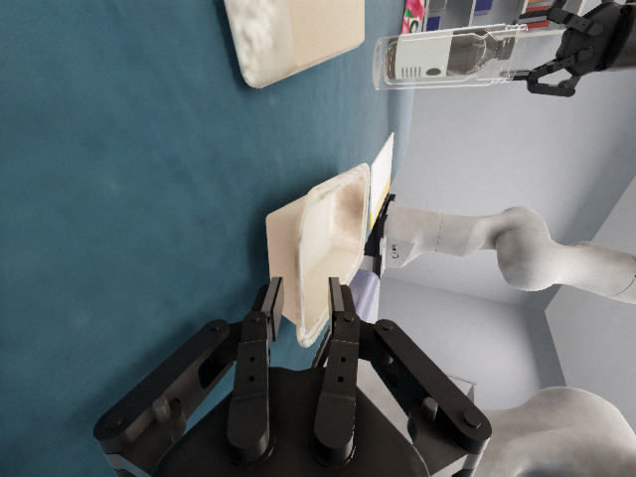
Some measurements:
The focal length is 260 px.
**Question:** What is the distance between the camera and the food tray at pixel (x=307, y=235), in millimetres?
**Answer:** 266

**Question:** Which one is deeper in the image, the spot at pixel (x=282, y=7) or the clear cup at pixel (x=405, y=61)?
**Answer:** clear cup at pixel (x=405, y=61)

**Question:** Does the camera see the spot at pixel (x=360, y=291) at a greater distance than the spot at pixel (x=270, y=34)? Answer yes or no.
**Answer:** Yes

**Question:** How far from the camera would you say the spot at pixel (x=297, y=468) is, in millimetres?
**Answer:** 77

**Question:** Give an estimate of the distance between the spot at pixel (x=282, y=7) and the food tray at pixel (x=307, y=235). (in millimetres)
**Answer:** 178

